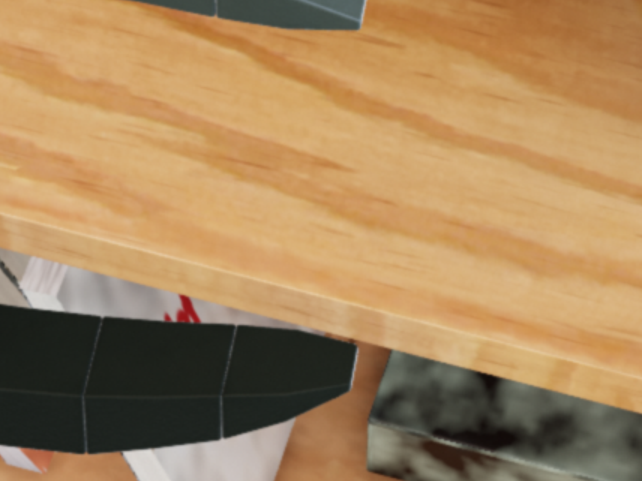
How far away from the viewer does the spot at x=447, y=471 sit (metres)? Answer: 1.56 meters
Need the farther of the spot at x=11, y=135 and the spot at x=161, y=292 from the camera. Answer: the spot at x=161, y=292
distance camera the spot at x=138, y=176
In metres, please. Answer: 1.25 meters
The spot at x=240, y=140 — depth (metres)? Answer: 1.26 meters
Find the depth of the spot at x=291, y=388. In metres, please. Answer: 0.62 meters
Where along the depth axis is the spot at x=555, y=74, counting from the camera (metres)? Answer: 1.27 meters
